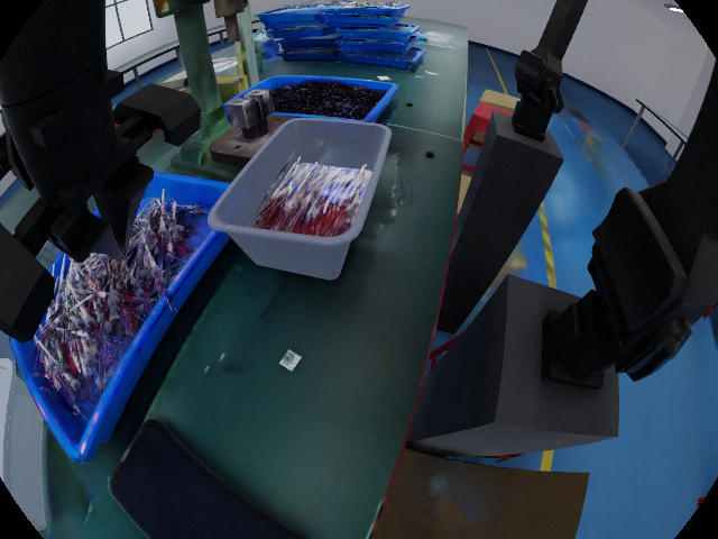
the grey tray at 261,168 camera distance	0.242 metres.
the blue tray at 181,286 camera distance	0.183 metres.
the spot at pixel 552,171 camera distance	0.433 metres.
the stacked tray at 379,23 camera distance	0.551 metres.
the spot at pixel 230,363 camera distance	0.192 metres.
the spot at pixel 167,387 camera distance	0.175 metres.
